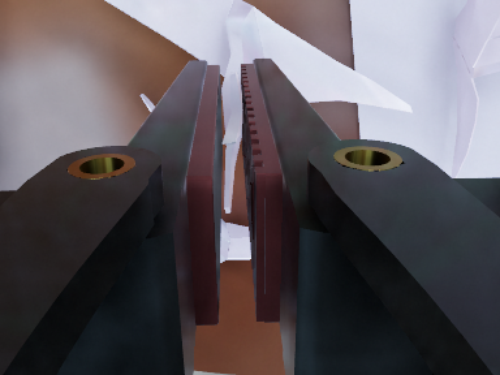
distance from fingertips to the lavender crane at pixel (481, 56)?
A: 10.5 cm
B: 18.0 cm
A
